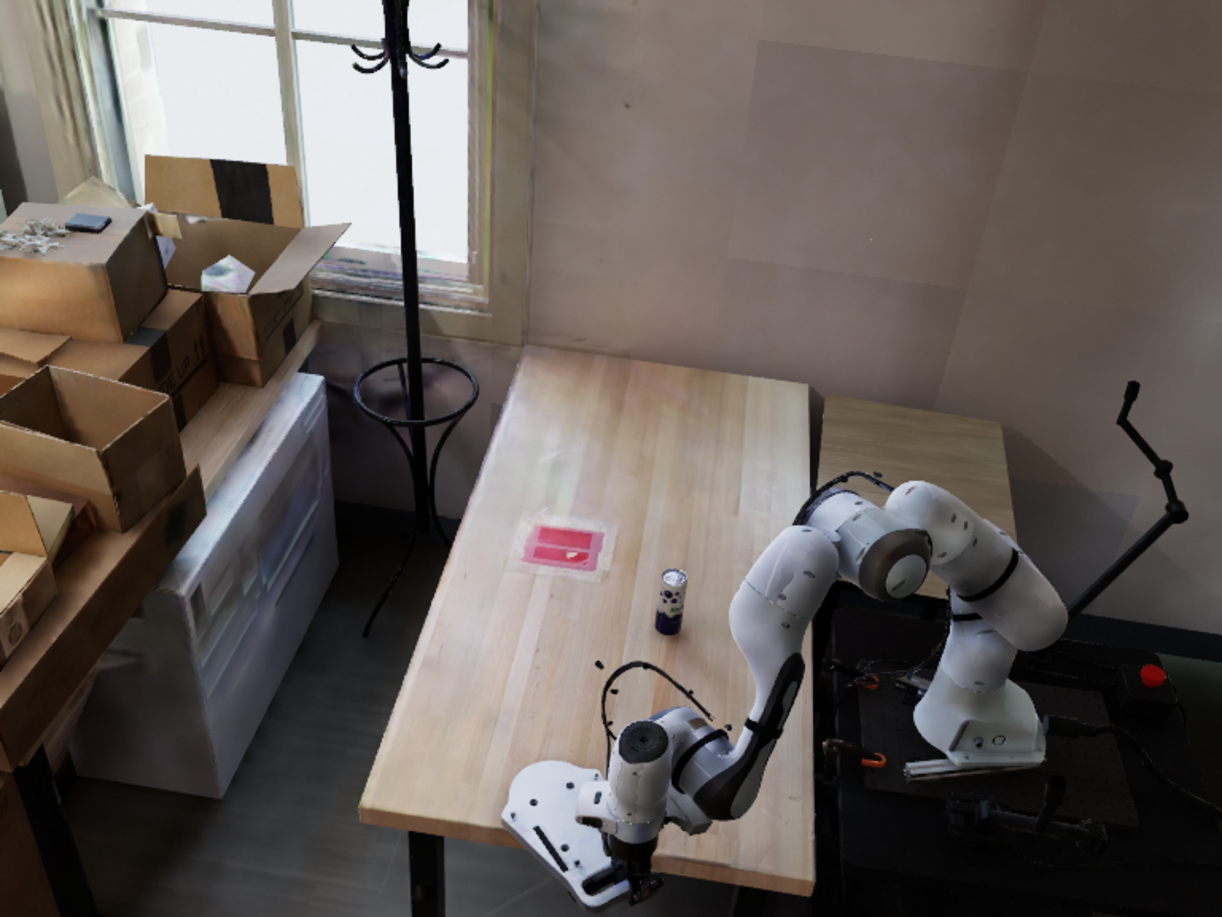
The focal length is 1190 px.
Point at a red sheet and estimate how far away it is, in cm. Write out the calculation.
Pixel: (537, 543)
Endpoints: (514, 539), (612, 553)
Span in pixels = √((612 - 514)² + (553 - 539)²) = 99 px
Real span ≈ 21.0 cm
Depth = focal length × real span / span in pixels = 1190 × 21.0 / 99 = 252.4 cm
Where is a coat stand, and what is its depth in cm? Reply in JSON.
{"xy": [398, 42], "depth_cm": 246.8}
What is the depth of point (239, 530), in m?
2.67
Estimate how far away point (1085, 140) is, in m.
2.65
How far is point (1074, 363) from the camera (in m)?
2.97
